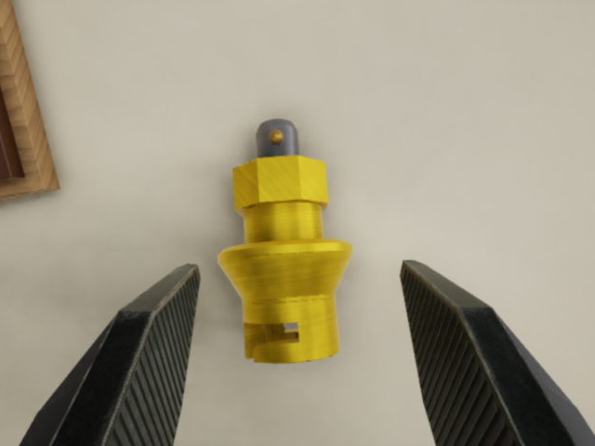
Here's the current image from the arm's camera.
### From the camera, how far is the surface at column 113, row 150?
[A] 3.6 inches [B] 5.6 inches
[B] 5.6 inches

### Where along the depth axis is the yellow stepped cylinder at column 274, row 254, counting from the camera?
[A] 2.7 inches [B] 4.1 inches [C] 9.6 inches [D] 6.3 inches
[B] 4.1 inches

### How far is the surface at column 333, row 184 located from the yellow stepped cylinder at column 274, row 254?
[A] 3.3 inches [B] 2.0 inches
[B] 2.0 inches

